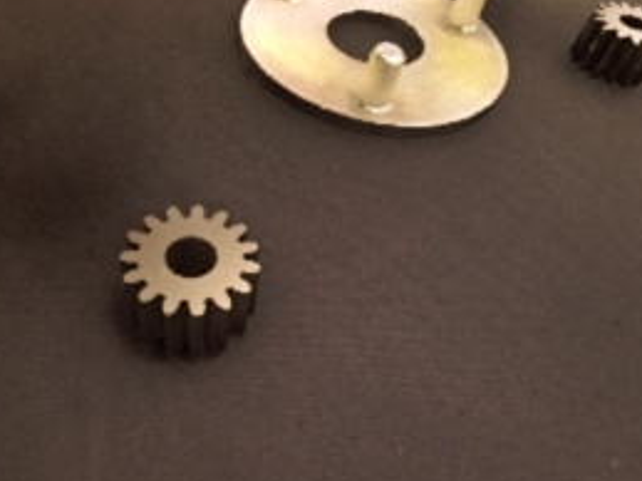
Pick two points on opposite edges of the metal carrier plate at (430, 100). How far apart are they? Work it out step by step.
Real size: about 13.6 cm
Opposite edges: (240, 21), (507, 69)
Size in pixels = sqrt((507 - 240)^2 + (69 - 21)^2) = 271 px
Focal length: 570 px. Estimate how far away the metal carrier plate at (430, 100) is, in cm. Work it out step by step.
Distance from the camera = focal length * real size / size in pixels = 570 * 13.6 / 271 = 28.6 cm
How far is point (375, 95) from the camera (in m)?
0.248
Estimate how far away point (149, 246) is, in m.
0.172
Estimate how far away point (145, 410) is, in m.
0.168
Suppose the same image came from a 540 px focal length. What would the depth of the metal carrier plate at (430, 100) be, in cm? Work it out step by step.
Distance from the camera = focal length * real size / size in pixels = 540 * 13.6 / 271 = 27.1 cm
